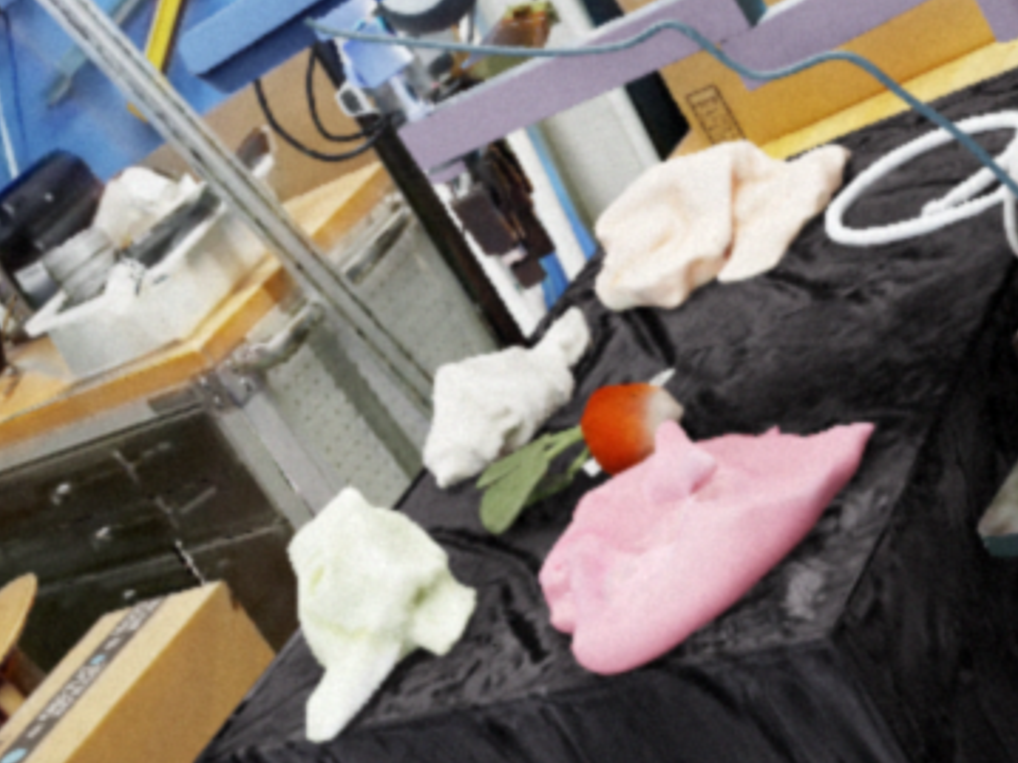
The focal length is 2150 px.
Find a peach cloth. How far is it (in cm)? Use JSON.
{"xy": [676, 236], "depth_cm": 205.6}
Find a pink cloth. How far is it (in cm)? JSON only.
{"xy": [656, 551], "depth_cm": 150.5}
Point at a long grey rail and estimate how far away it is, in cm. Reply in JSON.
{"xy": [276, 234], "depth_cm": 271.8}
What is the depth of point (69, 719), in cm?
228.6
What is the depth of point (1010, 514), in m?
1.456
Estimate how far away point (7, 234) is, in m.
3.239
